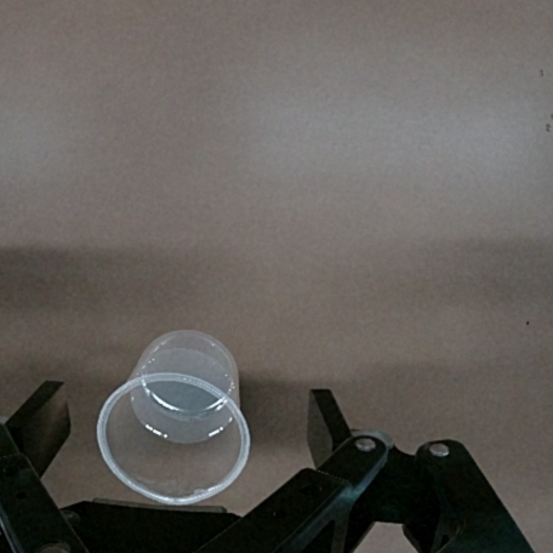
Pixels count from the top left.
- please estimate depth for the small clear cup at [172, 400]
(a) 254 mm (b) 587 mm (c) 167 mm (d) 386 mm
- (c)
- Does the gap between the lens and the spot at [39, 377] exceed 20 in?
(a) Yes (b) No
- (b)
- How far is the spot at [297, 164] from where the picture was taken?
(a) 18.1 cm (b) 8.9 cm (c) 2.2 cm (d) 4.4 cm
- (a)
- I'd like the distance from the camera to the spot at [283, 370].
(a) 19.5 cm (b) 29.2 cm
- (a)
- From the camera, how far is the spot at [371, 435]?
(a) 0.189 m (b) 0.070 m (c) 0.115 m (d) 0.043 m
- (c)
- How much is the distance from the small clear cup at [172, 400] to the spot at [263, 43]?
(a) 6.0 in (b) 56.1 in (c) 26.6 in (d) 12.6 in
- (a)
